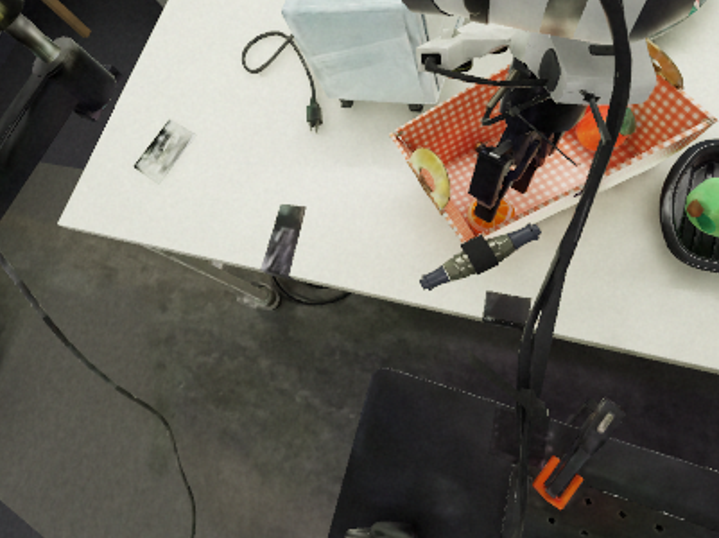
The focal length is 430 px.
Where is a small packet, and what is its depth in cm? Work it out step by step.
Position in the image: (155, 169)
Edge pixels: (145, 175), (182, 127)
Size in pixels = sqrt((182 - 145)^2 + (175 - 127)^2) = 61 px
Actual size ≈ 12.0 cm
Distance = focal length * actual size / size in pixels = 430 * 12.0 / 61 = 84.6 cm
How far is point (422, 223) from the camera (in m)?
0.59
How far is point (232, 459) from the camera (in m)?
1.37
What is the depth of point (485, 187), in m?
0.42
